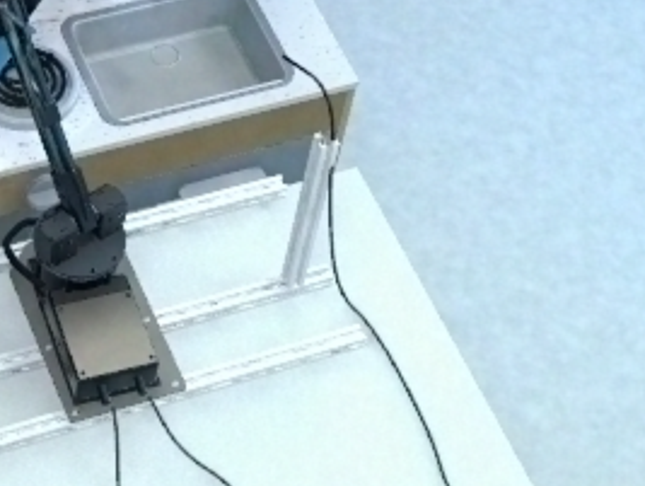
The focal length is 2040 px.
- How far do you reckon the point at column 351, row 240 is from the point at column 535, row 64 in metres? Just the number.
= 1.21
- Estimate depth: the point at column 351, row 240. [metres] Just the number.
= 2.34
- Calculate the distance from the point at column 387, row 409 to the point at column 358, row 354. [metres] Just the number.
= 0.07
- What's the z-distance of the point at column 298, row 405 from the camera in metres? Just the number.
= 2.20
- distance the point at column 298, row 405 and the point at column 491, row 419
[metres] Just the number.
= 0.21
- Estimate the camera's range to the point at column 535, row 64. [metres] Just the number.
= 3.46
